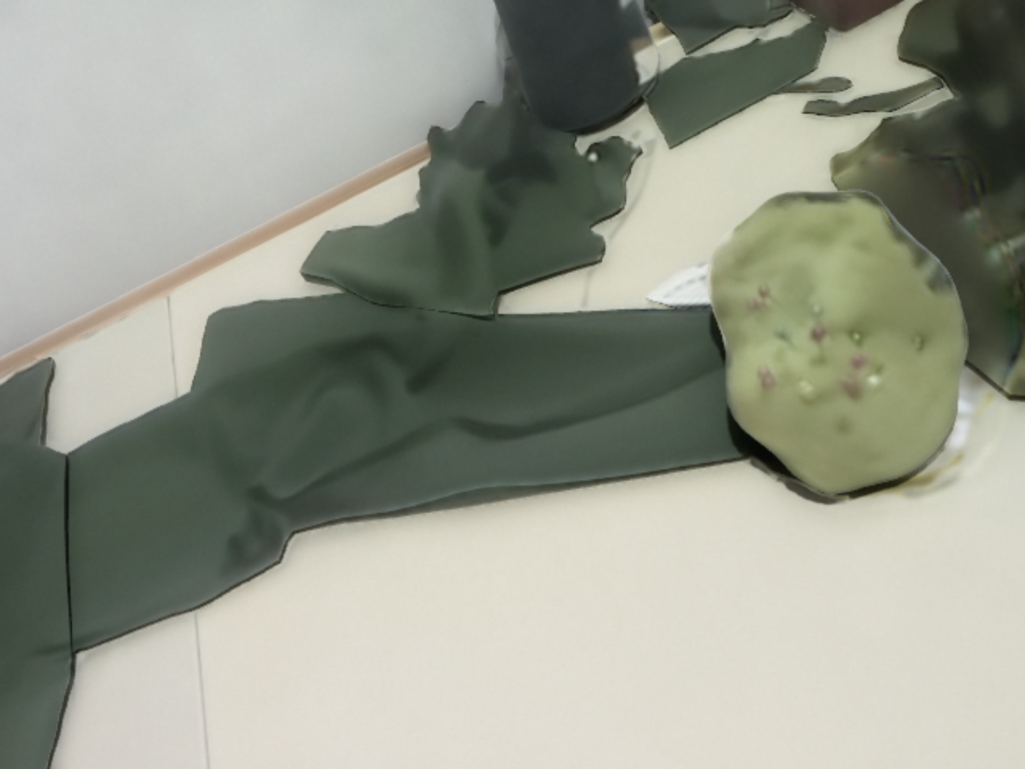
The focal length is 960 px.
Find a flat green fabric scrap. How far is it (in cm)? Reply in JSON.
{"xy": [668, 100], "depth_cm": 42.9}
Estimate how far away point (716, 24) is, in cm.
45.0
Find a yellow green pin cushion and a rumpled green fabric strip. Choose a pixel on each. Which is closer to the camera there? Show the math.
Yellow green pin cushion: pixel (793, 306), depth ≈ 27.9 cm
Rumpled green fabric strip: pixel (316, 402), depth ≈ 38.1 cm
Depths: 27.9 < 38.1
Closer to the camera: yellow green pin cushion
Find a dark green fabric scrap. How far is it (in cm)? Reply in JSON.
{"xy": [543, 202], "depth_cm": 40.8}
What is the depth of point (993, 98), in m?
0.345
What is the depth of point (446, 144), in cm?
46.0
